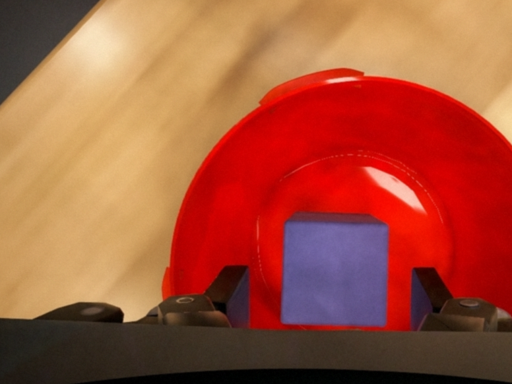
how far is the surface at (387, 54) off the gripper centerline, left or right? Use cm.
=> 2.8 centimetres right, approximately.
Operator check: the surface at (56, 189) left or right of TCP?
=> Left, judging by the image.
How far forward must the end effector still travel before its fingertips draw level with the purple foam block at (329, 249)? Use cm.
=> The purple foam block at (329, 249) is 3.0 centimetres ahead.
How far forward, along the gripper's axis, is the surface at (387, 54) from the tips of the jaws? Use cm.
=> Something like 12.0 centimetres.
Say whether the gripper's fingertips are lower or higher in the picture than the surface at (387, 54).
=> In the picture, the gripper's fingertips appear lower than the surface at (387, 54).
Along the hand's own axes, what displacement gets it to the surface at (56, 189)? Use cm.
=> The fingertips will meet the surface at (56, 189) after a gripper-frame move of 13.3 centimetres left, 2.0 centimetres up and 10.8 centimetres forward.
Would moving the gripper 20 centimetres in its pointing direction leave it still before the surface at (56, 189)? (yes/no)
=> No.
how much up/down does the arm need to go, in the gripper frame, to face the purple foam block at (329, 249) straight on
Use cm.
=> Target offset 0.8 centimetres up.
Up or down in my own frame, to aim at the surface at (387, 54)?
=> That's a move up.
